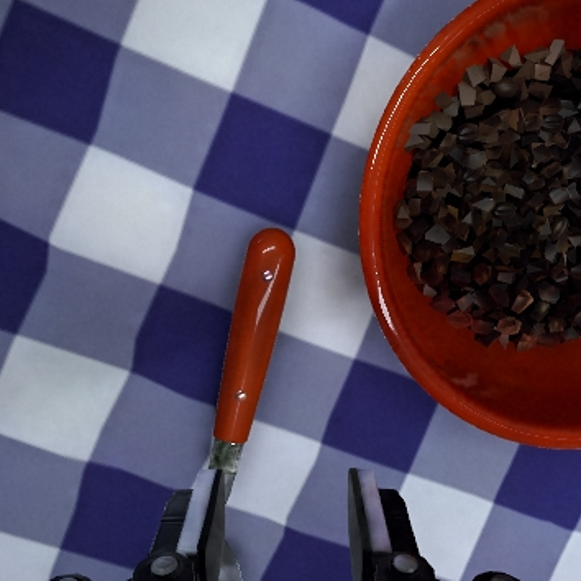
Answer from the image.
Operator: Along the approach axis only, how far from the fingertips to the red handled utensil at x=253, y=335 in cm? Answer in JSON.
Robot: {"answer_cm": 8.0}
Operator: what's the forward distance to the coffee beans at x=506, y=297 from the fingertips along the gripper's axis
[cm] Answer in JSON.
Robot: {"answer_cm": 8.3}
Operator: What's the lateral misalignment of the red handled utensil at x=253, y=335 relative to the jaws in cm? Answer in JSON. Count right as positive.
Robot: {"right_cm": -1.5}
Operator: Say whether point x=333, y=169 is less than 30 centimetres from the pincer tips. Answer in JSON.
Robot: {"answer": true}
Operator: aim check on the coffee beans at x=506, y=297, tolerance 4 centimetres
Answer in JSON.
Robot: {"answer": false}
